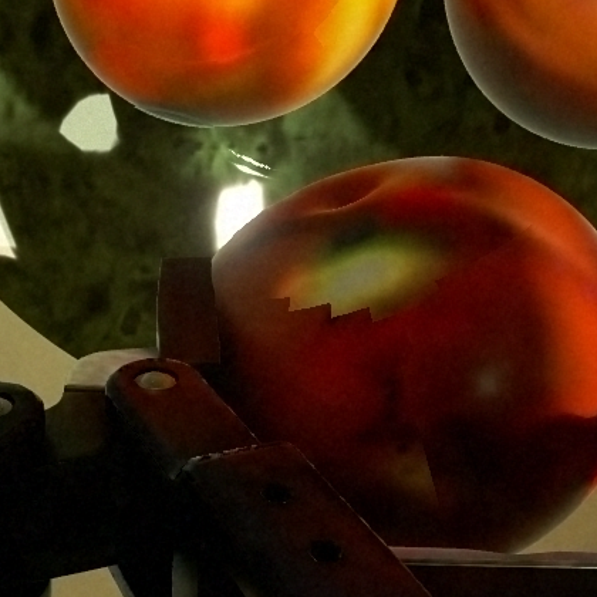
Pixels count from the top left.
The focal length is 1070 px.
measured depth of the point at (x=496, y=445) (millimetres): 131
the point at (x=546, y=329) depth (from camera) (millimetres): 132
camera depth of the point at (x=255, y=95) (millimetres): 185
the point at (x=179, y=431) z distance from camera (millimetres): 111
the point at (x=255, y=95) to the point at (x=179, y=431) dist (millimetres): 88
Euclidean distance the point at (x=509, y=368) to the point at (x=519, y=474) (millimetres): 14
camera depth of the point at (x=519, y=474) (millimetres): 133
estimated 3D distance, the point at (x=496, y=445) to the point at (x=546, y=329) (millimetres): 15
